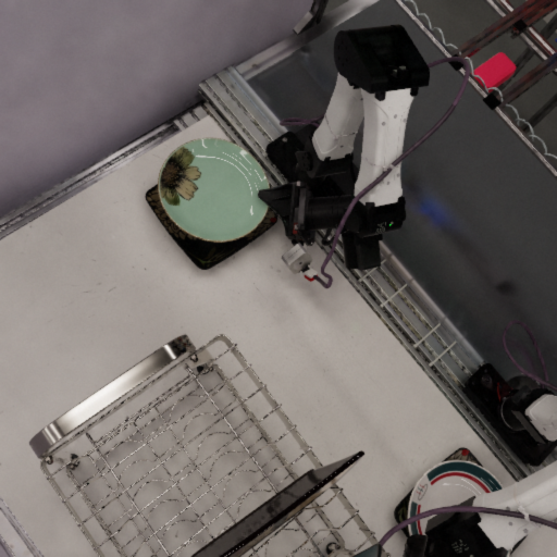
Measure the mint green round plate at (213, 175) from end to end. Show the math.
Physical size ≈ 18.7 cm
Endpoints: (158, 190), (260, 190)
Size in pixels = 260 - 158 = 102 px
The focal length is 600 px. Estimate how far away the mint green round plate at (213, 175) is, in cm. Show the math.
Distance from the camera = focal length * physical size / size in pixels = 600 * 18.7 / 102 = 110.0 cm
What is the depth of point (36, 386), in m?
1.018
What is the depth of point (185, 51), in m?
1.117
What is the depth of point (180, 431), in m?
1.043
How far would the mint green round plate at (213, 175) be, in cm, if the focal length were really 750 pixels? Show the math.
Distance from the camera = focal length * physical size / size in pixels = 750 * 18.7 / 102 = 137.5 cm
